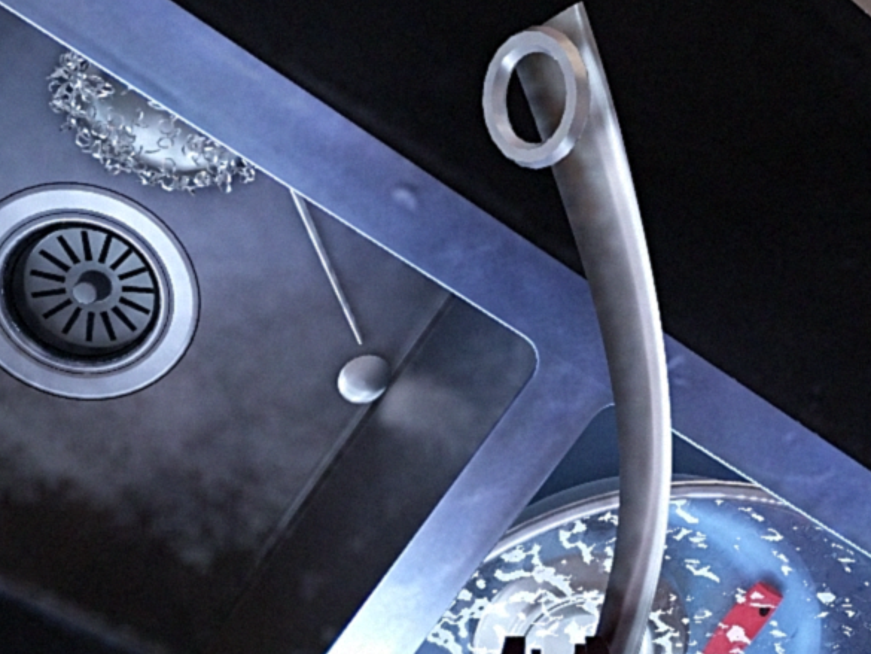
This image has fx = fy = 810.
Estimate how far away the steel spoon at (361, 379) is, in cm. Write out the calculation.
Physical span ≈ 2.6 cm
Edge pixels: (339, 379), (391, 379)
Apparent span = 391 - 339 = 52 px
Depth = focal length · physical span / apparent span = 810 · 2.6 / 52 = 40.5 cm
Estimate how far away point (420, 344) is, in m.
0.424
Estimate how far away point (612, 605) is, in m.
0.145
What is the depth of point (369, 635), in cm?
25.5
